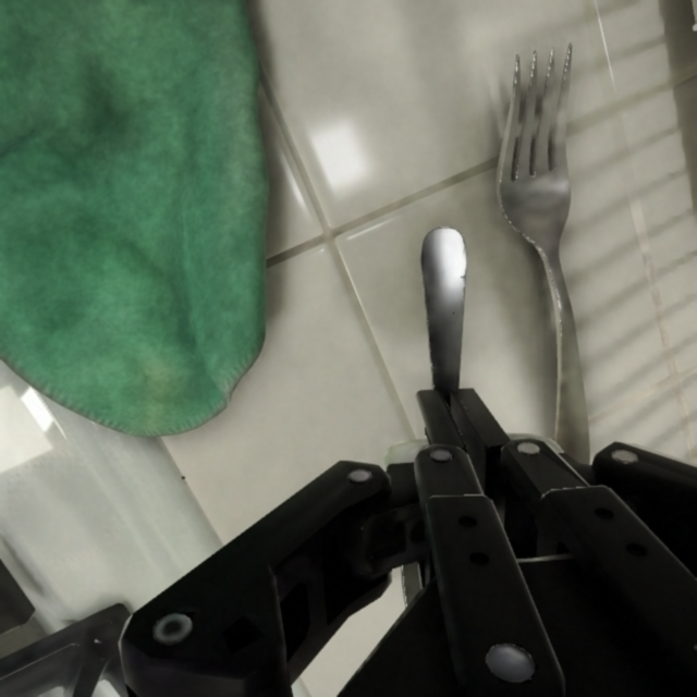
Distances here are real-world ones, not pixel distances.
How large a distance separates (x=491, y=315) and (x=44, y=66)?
0.157 m

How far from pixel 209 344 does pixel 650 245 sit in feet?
0.555

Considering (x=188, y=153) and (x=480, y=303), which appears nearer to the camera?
(x=188, y=153)

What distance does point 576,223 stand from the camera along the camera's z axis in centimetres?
20.4

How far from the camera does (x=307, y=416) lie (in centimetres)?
19.9

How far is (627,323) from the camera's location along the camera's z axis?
21.9cm

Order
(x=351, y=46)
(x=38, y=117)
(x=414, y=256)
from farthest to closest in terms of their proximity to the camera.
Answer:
(x=414, y=256), (x=351, y=46), (x=38, y=117)

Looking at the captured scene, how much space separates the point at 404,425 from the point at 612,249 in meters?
0.102

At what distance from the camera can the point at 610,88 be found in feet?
0.640

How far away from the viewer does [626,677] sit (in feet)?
0.227

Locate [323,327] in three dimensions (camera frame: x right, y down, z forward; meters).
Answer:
(-0.008, -0.007, 0.192)

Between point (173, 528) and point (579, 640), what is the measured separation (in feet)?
0.533

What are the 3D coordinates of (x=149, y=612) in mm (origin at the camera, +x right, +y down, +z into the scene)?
(-29, 38, 81)

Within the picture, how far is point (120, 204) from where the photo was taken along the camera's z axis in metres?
0.159

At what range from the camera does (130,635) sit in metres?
0.077

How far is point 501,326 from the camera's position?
0.207 m

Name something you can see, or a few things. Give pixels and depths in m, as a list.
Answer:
- fork (535, 204): 0.195 m

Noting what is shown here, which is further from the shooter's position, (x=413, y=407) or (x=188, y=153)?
(x=413, y=407)
